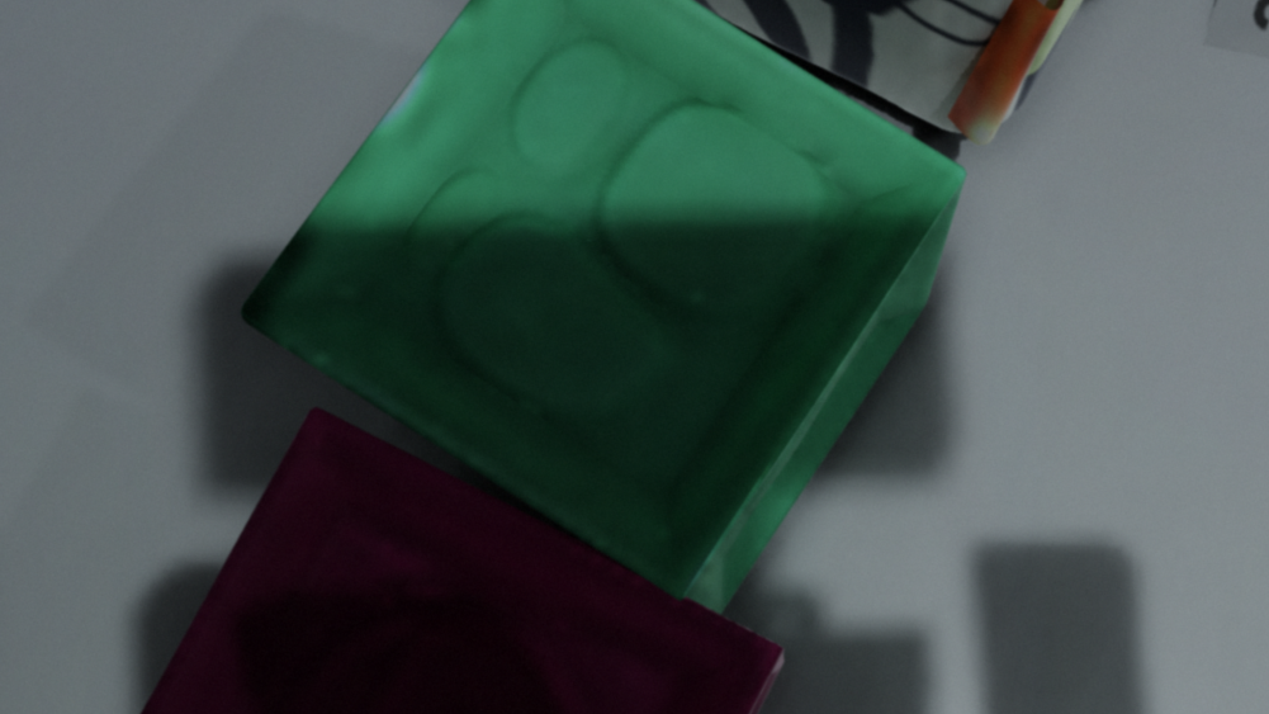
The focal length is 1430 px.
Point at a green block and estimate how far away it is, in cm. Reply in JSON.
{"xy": [657, 282], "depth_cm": 14.9}
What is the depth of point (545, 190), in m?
0.152
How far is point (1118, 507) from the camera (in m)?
0.199
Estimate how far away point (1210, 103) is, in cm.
20.7
